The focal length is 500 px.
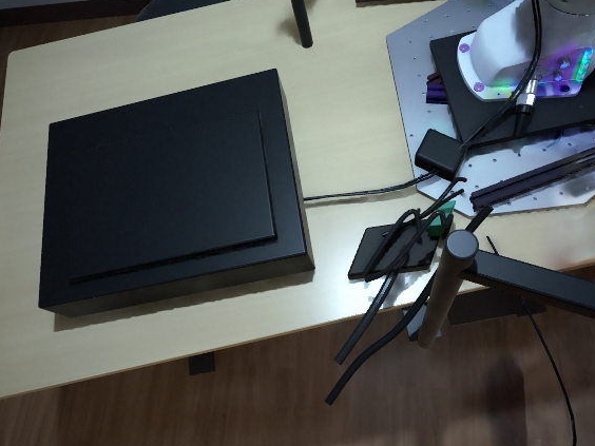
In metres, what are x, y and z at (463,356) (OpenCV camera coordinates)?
(0.492, 0.397, 1.479)

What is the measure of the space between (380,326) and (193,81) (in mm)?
938

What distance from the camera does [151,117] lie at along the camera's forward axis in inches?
34.99

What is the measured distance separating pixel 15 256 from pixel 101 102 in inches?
13.95

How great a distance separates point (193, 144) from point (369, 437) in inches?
40.93

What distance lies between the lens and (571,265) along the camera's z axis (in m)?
0.76

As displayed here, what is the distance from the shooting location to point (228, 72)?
1011mm

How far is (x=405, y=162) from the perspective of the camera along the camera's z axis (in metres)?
0.87

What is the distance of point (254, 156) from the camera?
2.622 ft

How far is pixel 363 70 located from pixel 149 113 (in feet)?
1.34

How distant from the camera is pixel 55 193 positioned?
865 millimetres

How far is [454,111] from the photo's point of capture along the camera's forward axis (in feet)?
2.73

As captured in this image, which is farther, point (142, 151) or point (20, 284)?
point (20, 284)

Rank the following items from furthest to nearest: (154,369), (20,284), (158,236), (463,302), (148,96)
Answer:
1. (154,369)
2. (463,302)
3. (148,96)
4. (20,284)
5. (158,236)

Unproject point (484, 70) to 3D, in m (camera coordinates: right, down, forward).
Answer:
(0.305, -0.249, 0.813)

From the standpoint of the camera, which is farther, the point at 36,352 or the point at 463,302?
the point at 463,302

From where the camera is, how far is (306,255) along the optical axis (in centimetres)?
75.0
